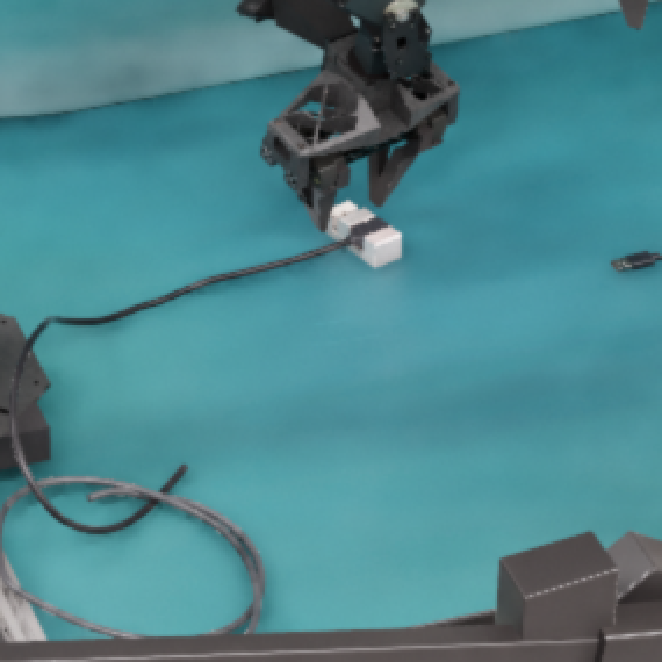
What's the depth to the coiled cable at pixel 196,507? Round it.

2.8 m.

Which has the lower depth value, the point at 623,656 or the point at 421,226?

The point at 623,656.

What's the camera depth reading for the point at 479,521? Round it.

2.8 m.

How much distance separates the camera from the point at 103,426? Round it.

2.9 m.

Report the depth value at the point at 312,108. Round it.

3.3 m.

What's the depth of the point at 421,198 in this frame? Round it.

3.2 m.

